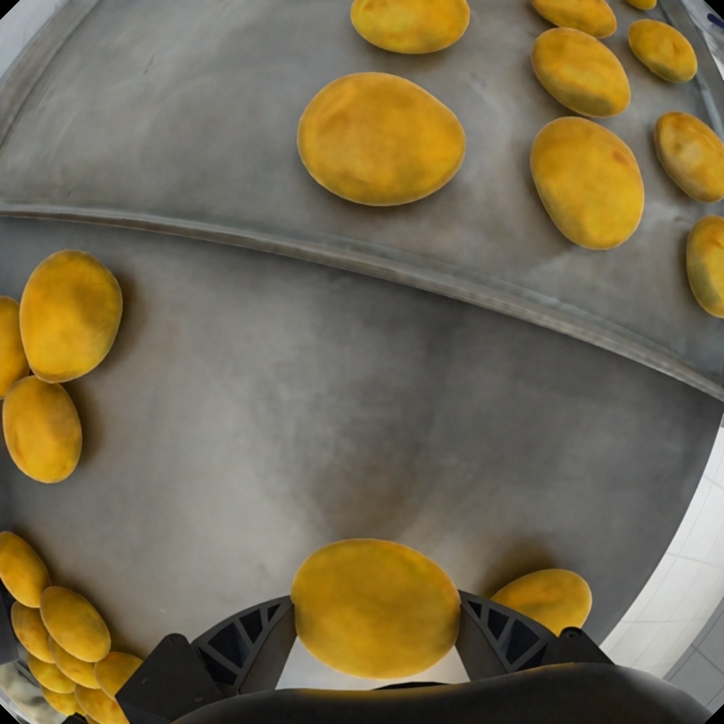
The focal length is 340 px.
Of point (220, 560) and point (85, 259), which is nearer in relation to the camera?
point (85, 259)

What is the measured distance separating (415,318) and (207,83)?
0.195 meters

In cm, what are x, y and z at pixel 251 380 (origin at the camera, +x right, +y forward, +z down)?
(-5.2, 15.5, 0.8)

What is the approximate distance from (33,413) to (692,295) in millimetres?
407

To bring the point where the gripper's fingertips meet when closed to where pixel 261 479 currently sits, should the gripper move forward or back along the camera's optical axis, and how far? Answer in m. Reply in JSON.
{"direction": "forward", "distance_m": 0.035}

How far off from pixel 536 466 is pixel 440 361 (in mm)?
77

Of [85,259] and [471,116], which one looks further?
[471,116]

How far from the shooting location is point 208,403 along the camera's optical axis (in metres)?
0.156

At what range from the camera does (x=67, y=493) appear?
0.518 feet

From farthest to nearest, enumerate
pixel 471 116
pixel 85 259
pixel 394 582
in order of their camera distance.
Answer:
pixel 471 116
pixel 85 259
pixel 394 582

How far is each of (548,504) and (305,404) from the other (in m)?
0.140

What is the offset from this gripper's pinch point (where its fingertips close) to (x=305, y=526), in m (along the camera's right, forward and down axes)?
(-0.034, 0.036, -0.020)

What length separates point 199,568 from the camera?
15.8cm

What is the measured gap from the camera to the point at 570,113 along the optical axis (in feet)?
0.486

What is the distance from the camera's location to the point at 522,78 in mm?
148

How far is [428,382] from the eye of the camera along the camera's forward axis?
155 mm

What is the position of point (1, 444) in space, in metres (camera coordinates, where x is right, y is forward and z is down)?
(-0.286, 0.158, 0.065)

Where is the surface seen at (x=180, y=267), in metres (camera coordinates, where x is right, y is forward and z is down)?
(-0.093, 0.154, -0.048)

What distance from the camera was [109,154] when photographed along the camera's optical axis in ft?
0.492

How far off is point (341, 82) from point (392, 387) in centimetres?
13.9

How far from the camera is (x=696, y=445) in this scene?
15.5 centimetres

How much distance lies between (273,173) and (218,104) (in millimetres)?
70

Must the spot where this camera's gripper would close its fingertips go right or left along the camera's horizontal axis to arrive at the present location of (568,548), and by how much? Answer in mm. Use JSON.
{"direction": "right", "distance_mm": 118}

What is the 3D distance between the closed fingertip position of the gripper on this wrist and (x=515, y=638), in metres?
0.062

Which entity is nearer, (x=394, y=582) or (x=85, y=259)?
(x=394, y=582)

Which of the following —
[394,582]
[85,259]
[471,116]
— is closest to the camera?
[394,582]

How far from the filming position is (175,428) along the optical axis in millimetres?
156
